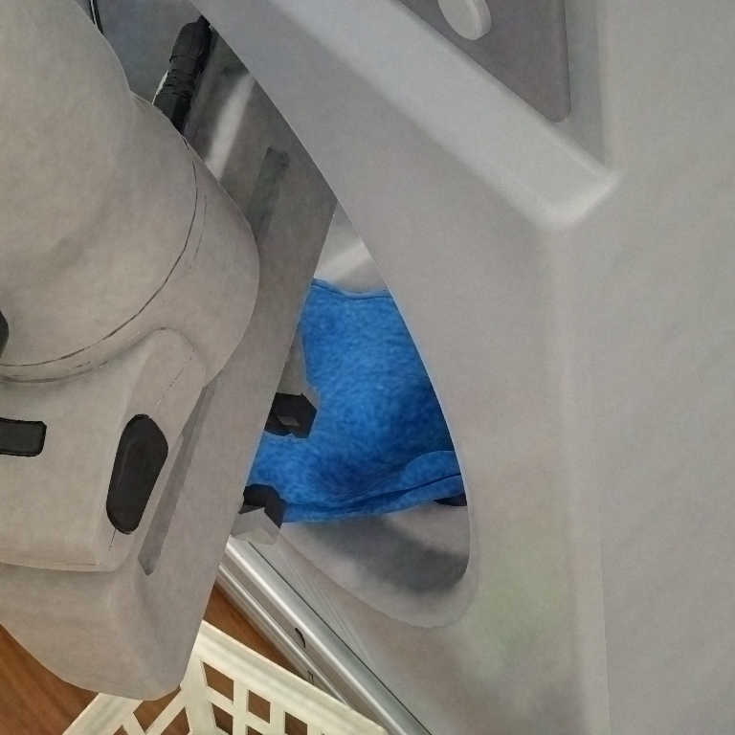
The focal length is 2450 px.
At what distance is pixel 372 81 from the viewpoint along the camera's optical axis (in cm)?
59.6

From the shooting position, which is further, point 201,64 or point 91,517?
point 201,64

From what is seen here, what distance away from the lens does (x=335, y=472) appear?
85.0cm

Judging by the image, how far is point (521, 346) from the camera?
608 millimetres

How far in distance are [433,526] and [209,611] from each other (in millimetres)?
160

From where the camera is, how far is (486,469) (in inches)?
26.61

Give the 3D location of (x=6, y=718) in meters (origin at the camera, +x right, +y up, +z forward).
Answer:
(-0.139, -0.135, 0.939)

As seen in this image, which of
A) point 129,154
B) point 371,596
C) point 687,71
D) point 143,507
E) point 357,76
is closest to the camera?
point 687,71

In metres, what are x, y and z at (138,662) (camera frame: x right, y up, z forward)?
(-0.067, -0.086, 0.712)

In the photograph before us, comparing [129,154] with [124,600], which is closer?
[129,154]

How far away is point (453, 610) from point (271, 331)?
0.10 meters

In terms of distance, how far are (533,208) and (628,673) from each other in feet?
0.67

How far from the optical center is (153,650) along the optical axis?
2.356 ft

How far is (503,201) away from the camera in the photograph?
1.867ft

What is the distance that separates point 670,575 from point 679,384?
0.275ft

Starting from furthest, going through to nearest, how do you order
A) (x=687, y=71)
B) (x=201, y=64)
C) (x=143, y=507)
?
(x=201, y=64) > (x=143, y=507) > (x=687, y=71)

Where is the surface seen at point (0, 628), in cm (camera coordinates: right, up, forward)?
(-14.5, -10.3, 96.6)

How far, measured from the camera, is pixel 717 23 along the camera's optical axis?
1.787 ft

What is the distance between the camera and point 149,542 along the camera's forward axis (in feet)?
2.37

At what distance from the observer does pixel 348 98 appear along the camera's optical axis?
61.2 centimetres

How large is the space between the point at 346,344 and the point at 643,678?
0.21 metres

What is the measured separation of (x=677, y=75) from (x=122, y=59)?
0.36 metres
